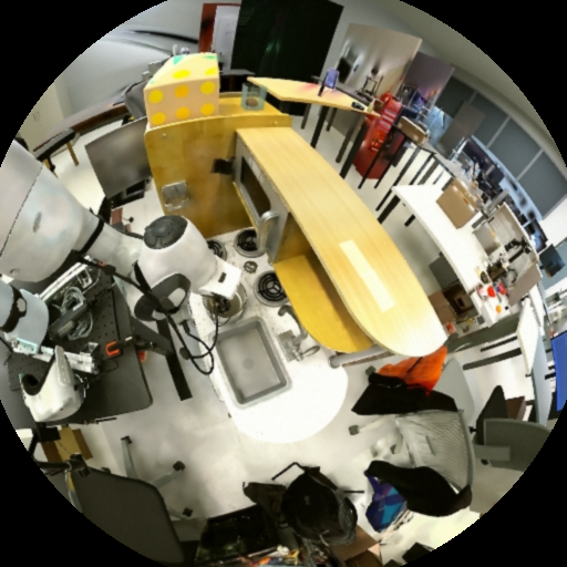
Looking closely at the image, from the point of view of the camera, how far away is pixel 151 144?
0.349 m

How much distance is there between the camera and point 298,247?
0.455 meters

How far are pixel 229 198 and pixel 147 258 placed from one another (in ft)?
1.475

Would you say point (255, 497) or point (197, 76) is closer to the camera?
point (197, 76)

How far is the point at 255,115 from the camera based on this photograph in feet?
1.332

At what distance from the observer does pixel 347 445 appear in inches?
38.30

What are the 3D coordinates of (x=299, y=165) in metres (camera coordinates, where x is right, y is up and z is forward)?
(0.032, 0.238, 0.380)

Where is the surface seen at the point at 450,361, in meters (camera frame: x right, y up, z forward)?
(0.917, -0.430, 0.850)

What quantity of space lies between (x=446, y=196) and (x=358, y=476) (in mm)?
2073

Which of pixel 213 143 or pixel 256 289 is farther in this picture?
pixel 256 289

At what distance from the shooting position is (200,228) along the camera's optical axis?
0.695 m

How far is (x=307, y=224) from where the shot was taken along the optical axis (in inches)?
12.03

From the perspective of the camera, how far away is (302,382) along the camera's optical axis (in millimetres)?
594

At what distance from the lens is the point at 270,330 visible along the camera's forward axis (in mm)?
650

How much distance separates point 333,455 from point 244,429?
85.1 centimetres

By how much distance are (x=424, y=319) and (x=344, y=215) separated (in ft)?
0.704

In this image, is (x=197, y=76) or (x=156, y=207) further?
(x=156, y=207)
